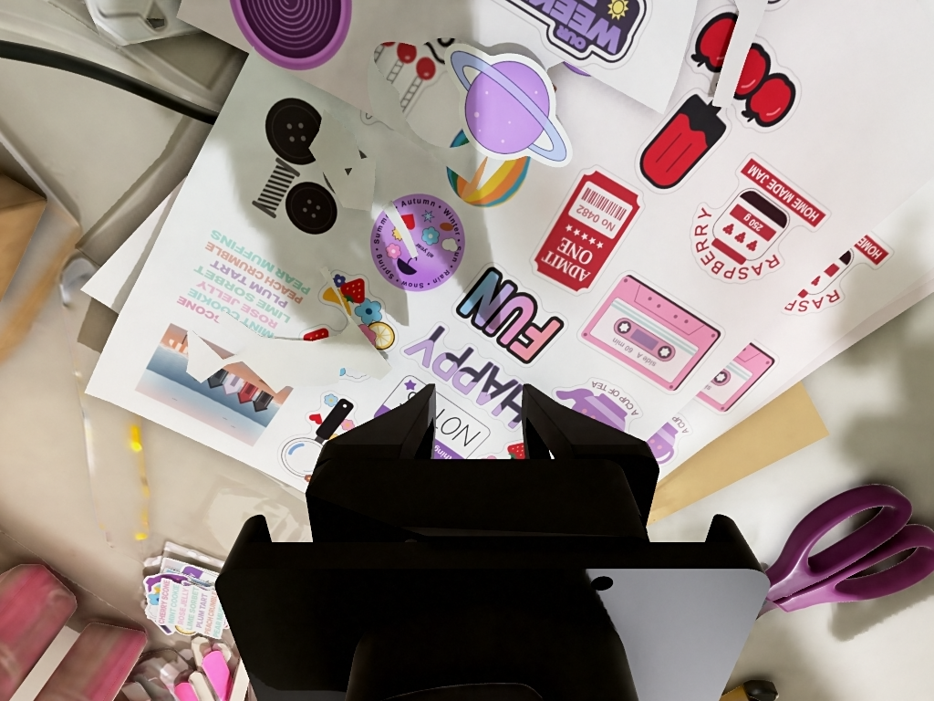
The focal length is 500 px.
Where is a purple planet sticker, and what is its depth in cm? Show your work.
Location: (511, 116)
Opposite edges: (459, 120), (554, 90)
Apparent size = √((554 − 459)² + (120 − 90)²) = 100 px
True size ≈ 3.3 cm
Distance = focal length × true size ÷ apparent size = 500 × 3.3 ÷ 100 = 16.5 cm
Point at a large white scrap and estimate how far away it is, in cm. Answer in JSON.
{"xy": [275, 372], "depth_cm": 21.6}
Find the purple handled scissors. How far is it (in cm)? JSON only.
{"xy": [823, 577], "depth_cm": 25.8}
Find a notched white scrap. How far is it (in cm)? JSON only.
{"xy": [336, 139], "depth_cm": 17.2}
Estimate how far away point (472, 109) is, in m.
0.17
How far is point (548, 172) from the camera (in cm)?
17.9
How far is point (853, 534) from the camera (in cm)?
25.6
